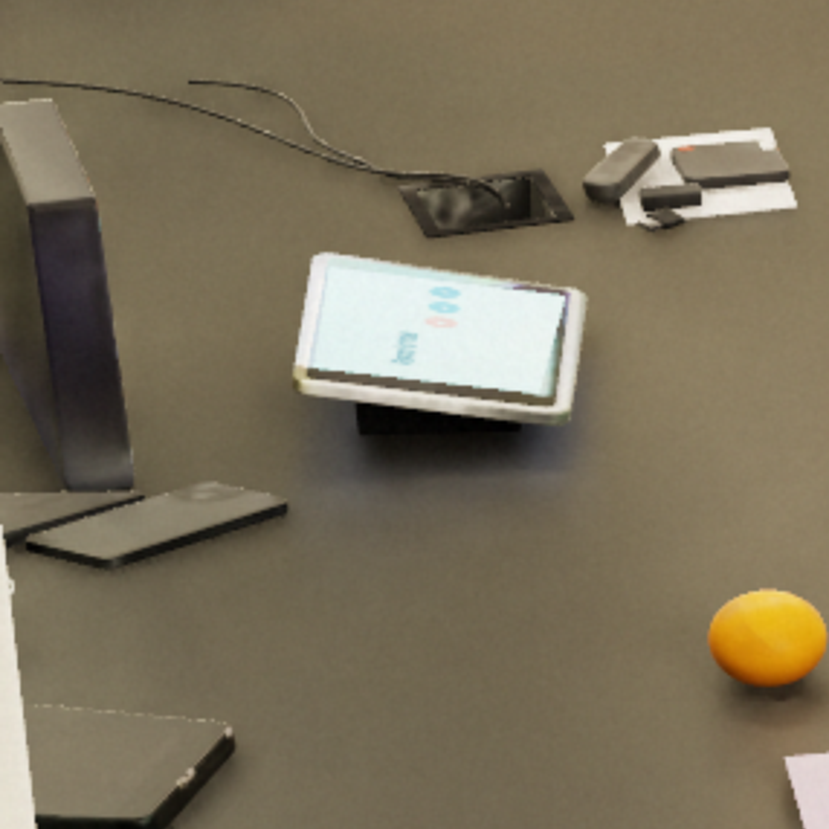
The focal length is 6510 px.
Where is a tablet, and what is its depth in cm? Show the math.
Position in the image: (360, 337)
Endpoints: (298, 336), (576, 376)
Size in pixels = √((576 − 298)² + (376 − 336)²) = 281 px
True size ≈ 20.3 cm
Depth = focal length × true size ÷ size in pixels = 6510 × 20.3 ÷ 281 = 470.3 cm
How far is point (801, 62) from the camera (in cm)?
541.9
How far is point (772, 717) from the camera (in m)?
4.214
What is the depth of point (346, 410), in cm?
474.6
